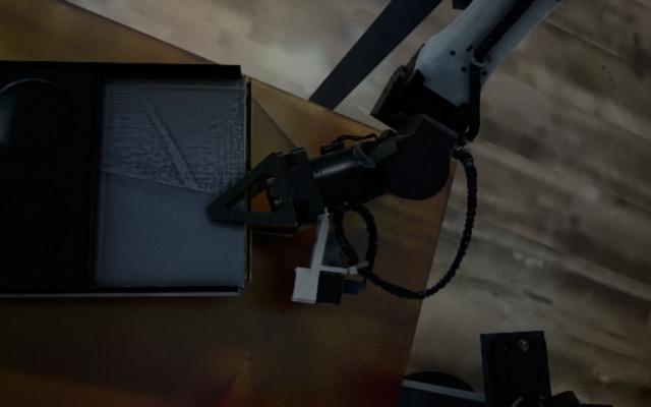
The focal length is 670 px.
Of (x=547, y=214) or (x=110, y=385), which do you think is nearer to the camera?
(x=110, y=385)

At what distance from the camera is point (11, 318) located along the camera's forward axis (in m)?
0.635

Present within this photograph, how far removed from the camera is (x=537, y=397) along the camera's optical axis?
762 millimetres

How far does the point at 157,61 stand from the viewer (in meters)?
0.721

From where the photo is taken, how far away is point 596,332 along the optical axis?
5.559ft

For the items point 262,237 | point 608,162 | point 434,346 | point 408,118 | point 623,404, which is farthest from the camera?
point 608,162

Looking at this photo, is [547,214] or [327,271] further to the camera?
[547,214]

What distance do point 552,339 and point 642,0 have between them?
3.403 feet

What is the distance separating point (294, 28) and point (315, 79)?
13.3 centimetres

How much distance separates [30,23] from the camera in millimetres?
688

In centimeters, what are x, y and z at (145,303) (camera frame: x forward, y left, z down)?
(67.4, 18.2, 10.1)

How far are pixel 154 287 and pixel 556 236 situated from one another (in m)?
1.353

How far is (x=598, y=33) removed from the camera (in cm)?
187.0

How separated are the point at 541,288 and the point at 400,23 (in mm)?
877

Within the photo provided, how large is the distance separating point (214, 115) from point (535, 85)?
1345 millimetres

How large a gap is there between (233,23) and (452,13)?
22.84 inches

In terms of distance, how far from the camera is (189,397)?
671 millimetres

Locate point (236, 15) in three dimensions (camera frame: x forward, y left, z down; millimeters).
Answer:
(1550, 207, -437)

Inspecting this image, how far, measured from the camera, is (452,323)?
157.8cm

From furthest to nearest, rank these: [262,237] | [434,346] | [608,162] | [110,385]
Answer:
[608,162] → [434,346] → [262,237] → [110,385]

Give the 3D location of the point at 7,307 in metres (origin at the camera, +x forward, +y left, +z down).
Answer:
(0.635, 0.303, 0.099)

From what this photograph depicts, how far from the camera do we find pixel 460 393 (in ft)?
2.989

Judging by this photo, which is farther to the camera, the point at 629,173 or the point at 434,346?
the point at 629,173
